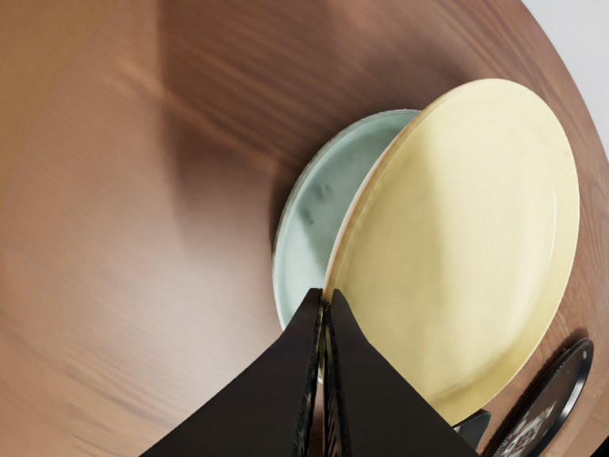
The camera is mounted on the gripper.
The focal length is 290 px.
(1) Depth reading at the round black tray at (550,413)?
Solution: 35.3 cm
(2) Depth reading at the surface at (411,147)?
Solution: 10.0 cm
(3) Depth reading at the surface at (137,245)?
Solution: 14.6 cm
(4) Depth reading at the surface at (361,96)?
Solution: 16.9 cm
(5) Depth reading at the surface at (166,54)?
Solution: 13.5 cm
(6) Depth reading at the surface at (417,4)?
Solution: 17.1 cm
